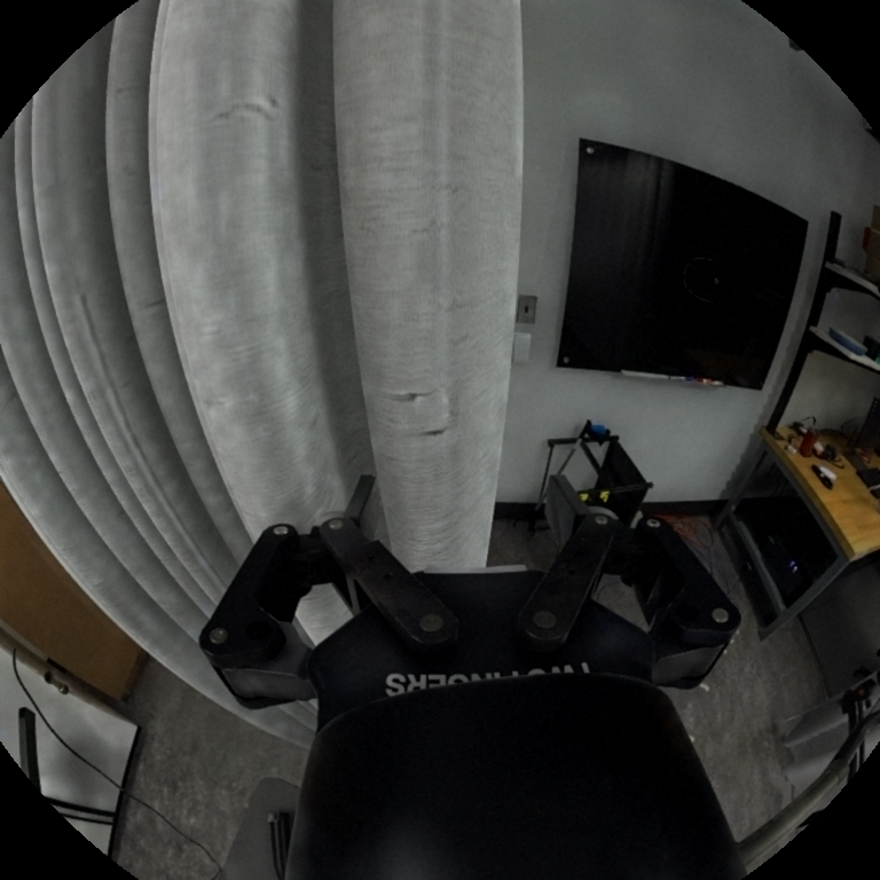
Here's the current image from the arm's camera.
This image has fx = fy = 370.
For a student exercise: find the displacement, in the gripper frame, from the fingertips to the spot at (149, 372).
23.4 centimeters to the left, then 5.4 centimeters up, then 6.5 centimeters forward.
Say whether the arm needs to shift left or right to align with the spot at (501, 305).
Right.
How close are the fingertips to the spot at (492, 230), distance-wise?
12.8 centimeters.
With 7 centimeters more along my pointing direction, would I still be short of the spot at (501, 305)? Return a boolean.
False
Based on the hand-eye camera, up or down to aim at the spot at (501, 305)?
Up.
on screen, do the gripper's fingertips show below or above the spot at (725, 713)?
Above.
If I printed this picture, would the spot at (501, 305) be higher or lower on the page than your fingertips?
Higher.
